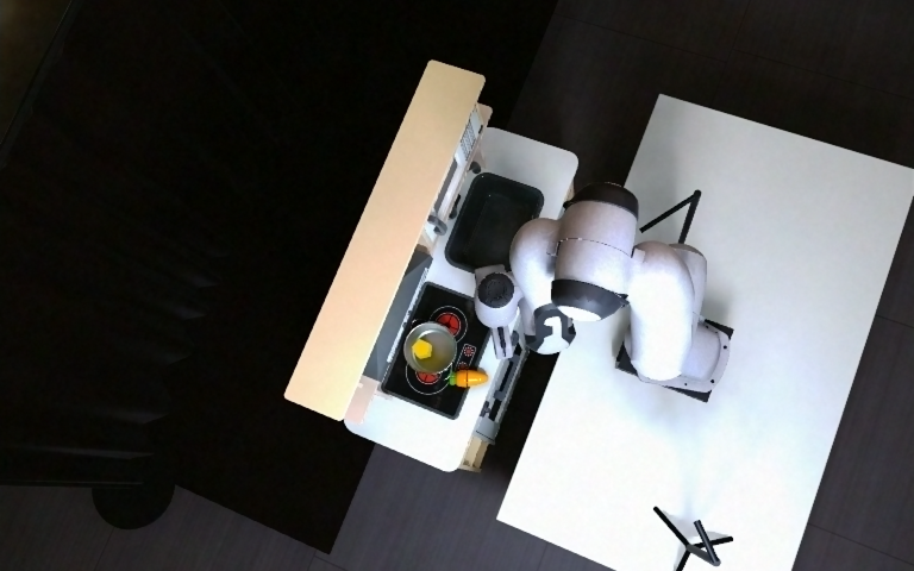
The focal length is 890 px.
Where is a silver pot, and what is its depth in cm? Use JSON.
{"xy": [437, 361], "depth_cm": 202.6}
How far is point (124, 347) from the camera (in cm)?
243.1
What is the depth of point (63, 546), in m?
2.64
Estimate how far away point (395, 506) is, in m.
2.52
